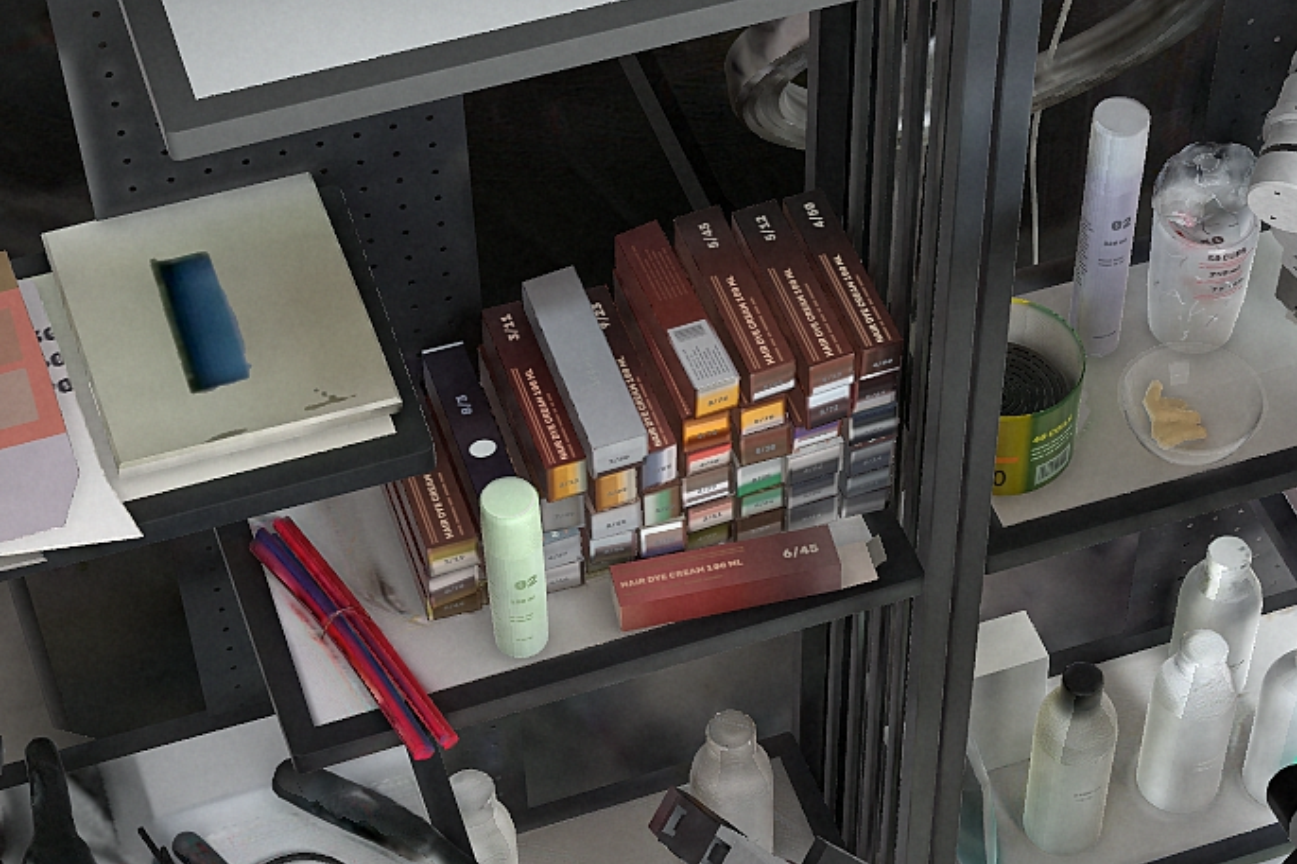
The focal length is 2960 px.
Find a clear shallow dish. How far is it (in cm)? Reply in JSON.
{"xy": [1203, 420], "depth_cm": 259.1}
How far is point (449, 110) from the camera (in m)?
2.326
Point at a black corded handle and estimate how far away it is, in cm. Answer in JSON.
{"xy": [360, 817], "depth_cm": 266.9}
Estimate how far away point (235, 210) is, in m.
2.294
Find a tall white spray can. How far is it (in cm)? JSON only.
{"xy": [1089, 311], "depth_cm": 260.0}
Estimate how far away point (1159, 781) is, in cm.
303.8
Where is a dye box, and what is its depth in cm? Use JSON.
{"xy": [575, 322], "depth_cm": 242.0}
